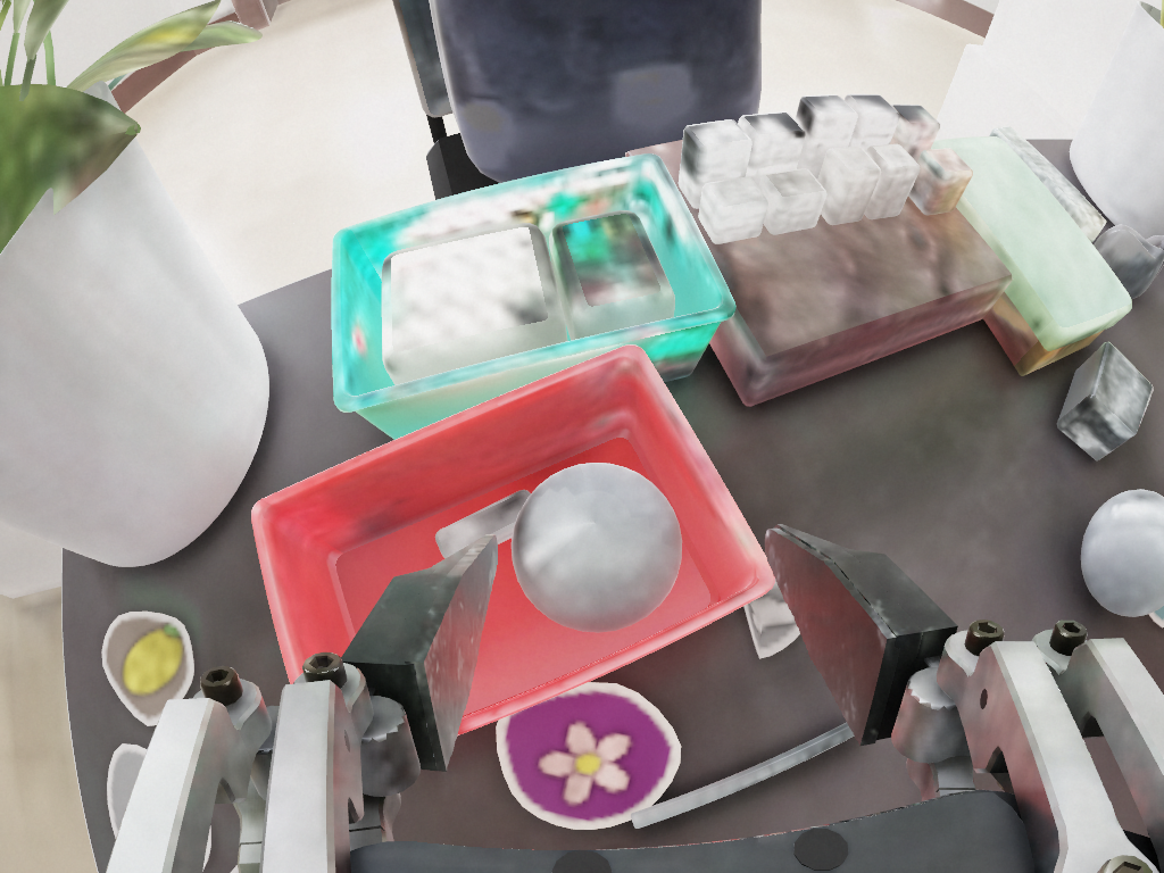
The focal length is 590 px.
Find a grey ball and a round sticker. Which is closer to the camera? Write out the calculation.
Grey ball: pixel (607, 572), depth ≈ 16.1 cm
Round sticker: pixel (135, 645), depth ≈ 20.2 cm
Depths: 16.1 < 20.2
Closer to the camera: grey ball
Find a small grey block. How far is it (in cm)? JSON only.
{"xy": [1114, 389], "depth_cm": 20.3}
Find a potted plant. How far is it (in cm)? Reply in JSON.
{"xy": [90, 458], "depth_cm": 14.9}
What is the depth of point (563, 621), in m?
0.172
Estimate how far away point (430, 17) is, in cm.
57.4
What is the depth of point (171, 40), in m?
0.112
